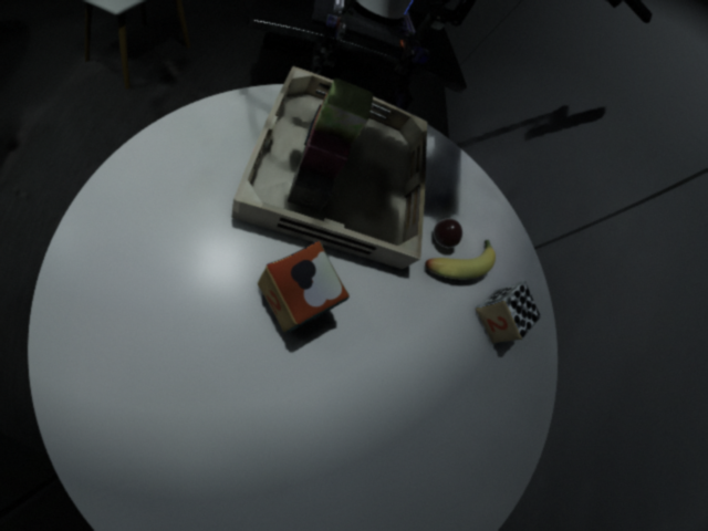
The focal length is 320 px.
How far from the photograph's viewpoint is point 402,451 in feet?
1.39

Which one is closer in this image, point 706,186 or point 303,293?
point 303,293

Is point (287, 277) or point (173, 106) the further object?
point (173, 106)

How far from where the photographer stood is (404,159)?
1.901 feet

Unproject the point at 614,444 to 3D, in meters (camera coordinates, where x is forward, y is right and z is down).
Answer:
(0.557, 0.701, 0.481)

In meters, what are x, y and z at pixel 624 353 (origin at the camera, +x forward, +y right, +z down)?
(0.627, 0.740, 0.240)

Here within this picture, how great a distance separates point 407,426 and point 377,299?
0.669 feet

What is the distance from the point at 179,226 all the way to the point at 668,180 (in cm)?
116.0

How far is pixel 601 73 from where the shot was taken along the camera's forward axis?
31.26 inches

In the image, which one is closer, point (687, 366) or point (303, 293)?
point (303, 293)

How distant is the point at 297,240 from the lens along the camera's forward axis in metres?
0.46

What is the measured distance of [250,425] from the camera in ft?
1.18

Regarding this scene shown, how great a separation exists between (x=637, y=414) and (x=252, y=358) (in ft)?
3.01

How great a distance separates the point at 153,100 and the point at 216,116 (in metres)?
1.11

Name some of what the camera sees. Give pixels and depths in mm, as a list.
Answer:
- yellow green block [345, 117]: 359 mm
- brown plum toy [446, 229]: 523 mm
- pink block [320, 158]: 397 mm
- yellow banana toy [466, 268]: 520 mm

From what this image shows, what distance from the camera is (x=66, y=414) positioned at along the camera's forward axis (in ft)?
0.85

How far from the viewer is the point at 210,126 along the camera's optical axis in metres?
0.45

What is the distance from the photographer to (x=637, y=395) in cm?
54.9
